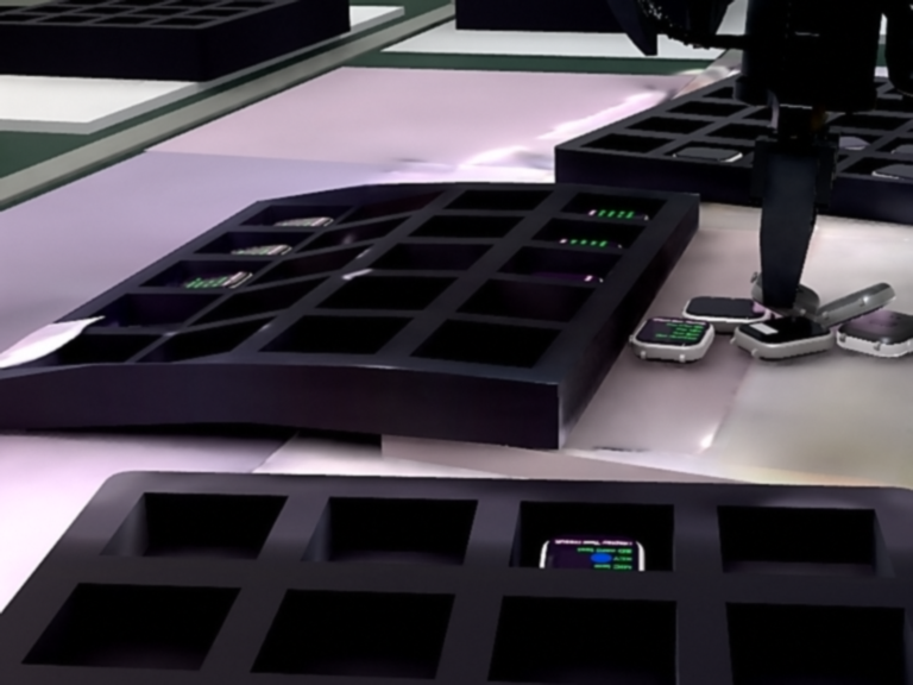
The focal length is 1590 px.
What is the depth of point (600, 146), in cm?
119.3
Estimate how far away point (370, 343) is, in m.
0.79
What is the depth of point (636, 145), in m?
1.20
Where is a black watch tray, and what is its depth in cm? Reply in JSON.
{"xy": [417, 362], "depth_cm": 71.7}
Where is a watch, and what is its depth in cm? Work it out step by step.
Location: (792, 345)
Opposite edges: (737, 346), (831, 330)
Span in pixels = √((831 - 737)² + (346 - 330)²) = 95 px
Physical span ≈ 4.8 cm
Depth = focal length · physical span / span in pixels = 1590 · 4.8 / 95 = 80.3 cm
